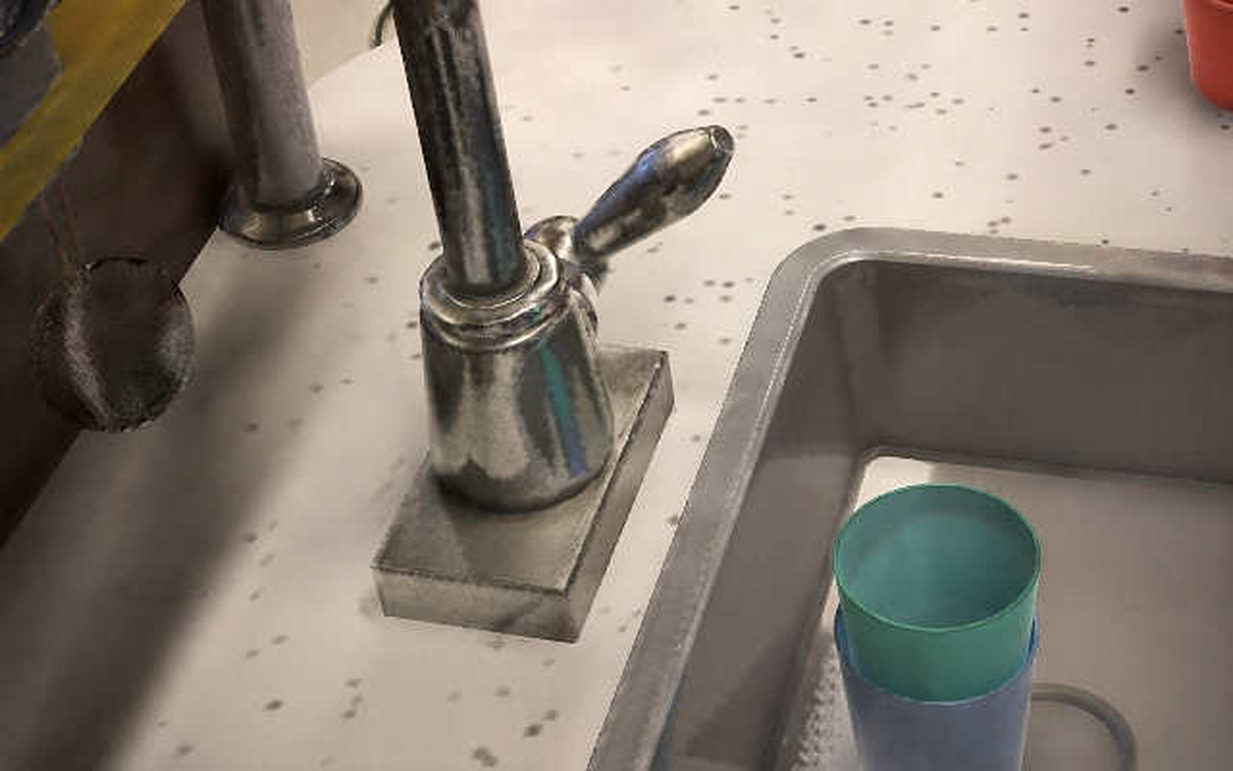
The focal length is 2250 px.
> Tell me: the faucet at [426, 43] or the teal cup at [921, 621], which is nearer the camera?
The faucet.
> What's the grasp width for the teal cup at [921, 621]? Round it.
2 inches.
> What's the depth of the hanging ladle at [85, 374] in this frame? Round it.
20 inches.
